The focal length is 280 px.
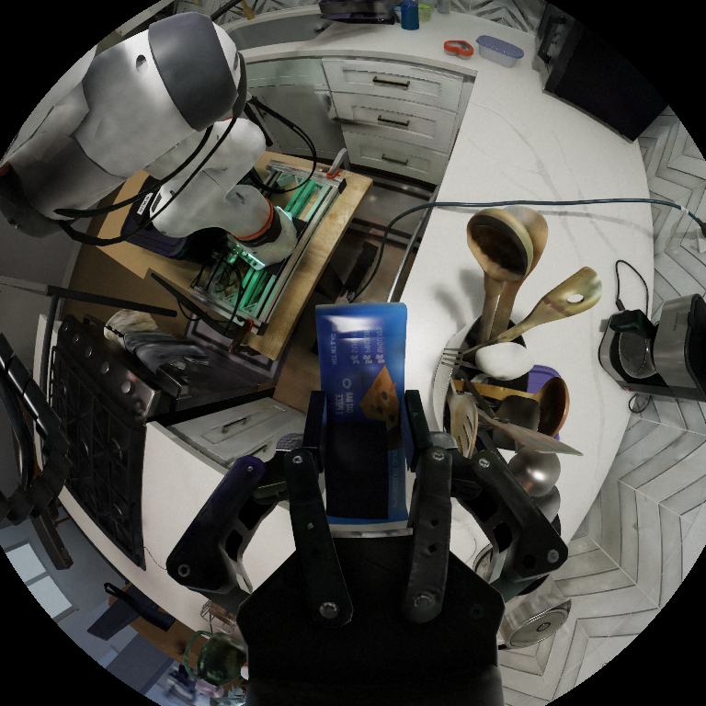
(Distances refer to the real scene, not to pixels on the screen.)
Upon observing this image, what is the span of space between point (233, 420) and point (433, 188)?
62.12 inches

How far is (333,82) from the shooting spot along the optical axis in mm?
732

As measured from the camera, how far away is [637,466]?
0.332 metres

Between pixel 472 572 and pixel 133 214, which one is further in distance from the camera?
pixel 133 214

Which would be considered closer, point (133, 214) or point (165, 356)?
point (133, 214)

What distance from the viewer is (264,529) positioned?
53.7 cm

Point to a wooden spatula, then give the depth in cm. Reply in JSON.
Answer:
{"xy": [540, 438], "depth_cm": 18.1}

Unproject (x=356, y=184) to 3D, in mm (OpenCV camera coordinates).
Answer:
(10, -500, 716)

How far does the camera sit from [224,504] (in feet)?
0.265

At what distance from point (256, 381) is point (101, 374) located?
0.743 meters

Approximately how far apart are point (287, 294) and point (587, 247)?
0.781m

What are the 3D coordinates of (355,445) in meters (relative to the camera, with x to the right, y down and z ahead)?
(0.001, 0.048, 0.138)

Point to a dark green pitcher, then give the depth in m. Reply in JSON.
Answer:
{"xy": [231, 642], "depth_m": 0.529}

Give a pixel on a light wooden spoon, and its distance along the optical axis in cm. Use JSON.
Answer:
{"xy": [546, 307], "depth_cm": 25.9}

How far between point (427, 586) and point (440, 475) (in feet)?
0.139

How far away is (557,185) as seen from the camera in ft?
1.471

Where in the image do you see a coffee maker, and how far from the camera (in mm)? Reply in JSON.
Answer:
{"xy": [607, 350], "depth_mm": 399}

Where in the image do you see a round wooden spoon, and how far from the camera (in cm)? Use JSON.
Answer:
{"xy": [506, 252], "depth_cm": 21.4}

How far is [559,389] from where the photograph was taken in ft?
0.830

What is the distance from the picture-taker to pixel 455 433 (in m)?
0.265

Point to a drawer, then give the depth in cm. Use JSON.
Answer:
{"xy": [432, 86], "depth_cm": 63.6}

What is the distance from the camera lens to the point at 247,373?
1.356m
